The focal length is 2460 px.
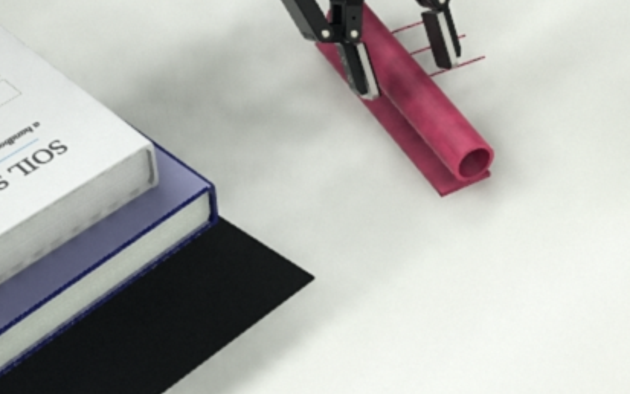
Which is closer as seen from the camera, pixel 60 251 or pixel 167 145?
pixel 60 251

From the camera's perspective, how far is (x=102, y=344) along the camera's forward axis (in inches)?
58.07

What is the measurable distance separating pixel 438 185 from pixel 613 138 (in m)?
0.121

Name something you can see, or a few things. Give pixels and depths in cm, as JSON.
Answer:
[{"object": "blue book", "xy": [51, 293], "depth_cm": 139.6}]

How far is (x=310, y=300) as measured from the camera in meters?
1.494

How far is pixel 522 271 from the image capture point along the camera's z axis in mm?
1502

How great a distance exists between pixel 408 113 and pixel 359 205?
0.071m

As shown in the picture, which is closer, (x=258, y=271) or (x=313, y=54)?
(x=258, y=271)

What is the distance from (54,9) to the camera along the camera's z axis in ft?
5.566

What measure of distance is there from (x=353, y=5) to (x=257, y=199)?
13.6 centimetres

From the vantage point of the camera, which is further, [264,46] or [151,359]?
[264,46]

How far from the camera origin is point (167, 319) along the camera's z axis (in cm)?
148.6

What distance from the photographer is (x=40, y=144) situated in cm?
143.2

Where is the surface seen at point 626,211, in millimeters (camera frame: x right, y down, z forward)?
(194, 9, 1532)

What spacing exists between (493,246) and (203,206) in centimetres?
18.5

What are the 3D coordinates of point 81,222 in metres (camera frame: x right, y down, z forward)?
(-0.135, 0.015, 1.431)

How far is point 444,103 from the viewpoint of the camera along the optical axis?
61.57 inches

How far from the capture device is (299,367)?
1457 mm
